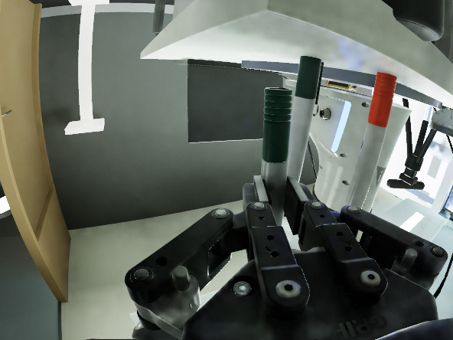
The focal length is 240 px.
Depth aside, aligning with the white marker at pixel 370,152 needs a move of 8.4cm right and 2.0cm up.
Distance from the fingertips to the grey whiteboard eraser at pixel 448,118: 43.1cm.
Measured along the approach axis, the fingertips are short of the white marker at pixel 370,152 by 1.9cm.
